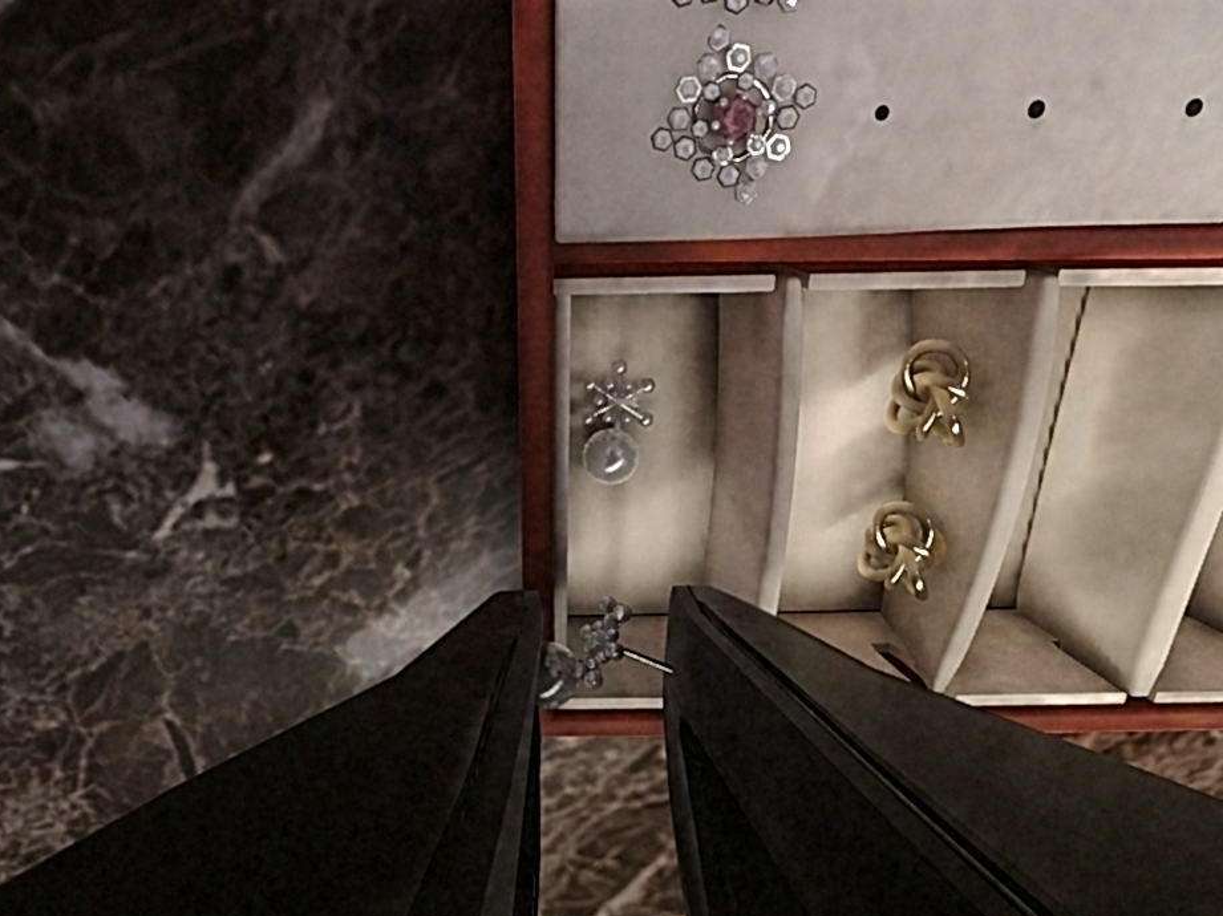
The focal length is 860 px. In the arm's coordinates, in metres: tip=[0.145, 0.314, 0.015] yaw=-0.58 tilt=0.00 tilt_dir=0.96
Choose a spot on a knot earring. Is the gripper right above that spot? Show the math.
Knot earring: pixel (883, 536)
Going straight down, the gripper lands at: (588, 531)
Gap right in the image ≈ 0.037 m
Gap up in the image ≈ 0.004 m
Image right, in the arm's axes = (cos(yaw), sin(yaw)) = (cos(-0.58), sin(-0.58)) = (0.836, -0.548)
Image up, in the arm's axes = (-sin(yaw), cos(yaw)) = (0.548, 0.836)
Move = gap right × image right + gap up × image up = 0.037 × (0.836, -0.548) + 0.004 × (0.548, 0.836) = (0.033, -0.017) m
Target = tip + move = (0.145, 0.314) + (0.033, -0.017) = (0.178, 0.297) m
Distance to move = √(0.033² + (-0.017)²) = 0.037 m
Lined up (within 0.02 m)? 0.037 ≥ 0.02, so no
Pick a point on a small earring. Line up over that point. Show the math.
Small earring: pixel (906, 393)
Going straight down, the gripper lands at: (588, 531)
Gap right in the image ≈ 0.037 m
Gap up in the image ≈ 0.023 m
Image right, in the arm's axes = (cos(yaw), sin(yaw)) = (cos(-0.58), sin(-0.58)) = (0.836, -0.548)
Image up, in the arm's axes = (-sin(yaw), cos(yaw)) = (0.548, 0.836)
Move = gap right × image right + gap up × image up = 0.037 × (0.836, -0.548) + 0.023 × (0.548, 0.836) = (0.044, -0.001) m
Target = tip + move = (0.145, 0.314) + (0.044, -0.001) = (0.189, 0.313) m
Distance to move = √(0.044² + (-0.001)²) = 0.044 m
Already lined up (within 0.02 m)? 0.044 ≥ 0.02, so no
